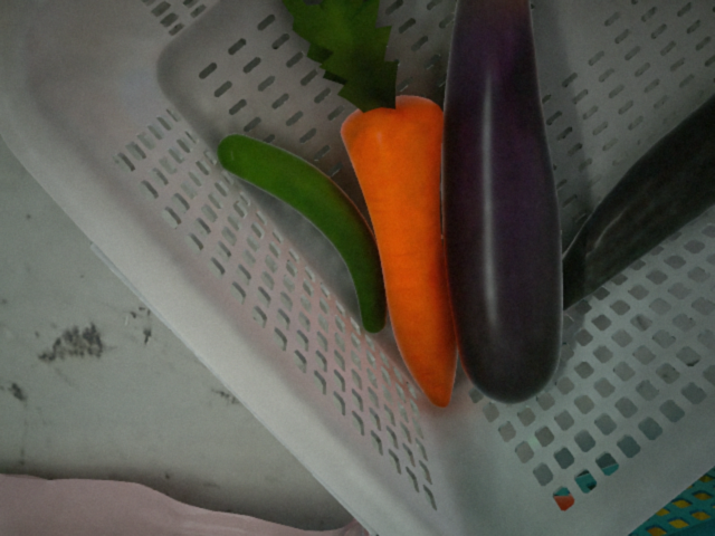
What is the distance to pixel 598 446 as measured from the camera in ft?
0.918

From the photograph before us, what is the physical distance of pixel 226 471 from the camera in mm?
339

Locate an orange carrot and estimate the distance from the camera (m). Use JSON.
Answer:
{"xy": [390, 180], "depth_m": 0.274}

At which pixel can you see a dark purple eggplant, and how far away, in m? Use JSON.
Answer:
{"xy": [521, 333], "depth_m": 0.287}

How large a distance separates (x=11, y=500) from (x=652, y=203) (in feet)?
0.984

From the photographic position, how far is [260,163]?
283 mm

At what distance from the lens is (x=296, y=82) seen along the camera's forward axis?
0.974 ft

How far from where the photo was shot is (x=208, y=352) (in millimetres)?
212

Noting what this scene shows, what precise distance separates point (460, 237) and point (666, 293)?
0.095 meters

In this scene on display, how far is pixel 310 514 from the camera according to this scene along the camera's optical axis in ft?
1.159

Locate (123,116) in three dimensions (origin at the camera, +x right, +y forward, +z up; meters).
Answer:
(-0.074, 0.231, 0.048)

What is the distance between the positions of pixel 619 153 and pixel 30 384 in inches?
11.01

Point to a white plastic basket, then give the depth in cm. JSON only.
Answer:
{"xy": [63, 101], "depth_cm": 19.9}

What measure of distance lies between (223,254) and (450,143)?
0.349ft

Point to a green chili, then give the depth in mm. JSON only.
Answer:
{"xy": [289, 176], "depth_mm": 287}

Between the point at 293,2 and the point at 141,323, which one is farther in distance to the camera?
the point at 141,323

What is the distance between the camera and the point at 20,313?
301mm

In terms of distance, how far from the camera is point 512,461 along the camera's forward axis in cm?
29.6

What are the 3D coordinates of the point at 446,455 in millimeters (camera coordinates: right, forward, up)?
(37, 305, -78)

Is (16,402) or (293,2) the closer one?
(293,2)

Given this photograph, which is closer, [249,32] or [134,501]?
[249,32]
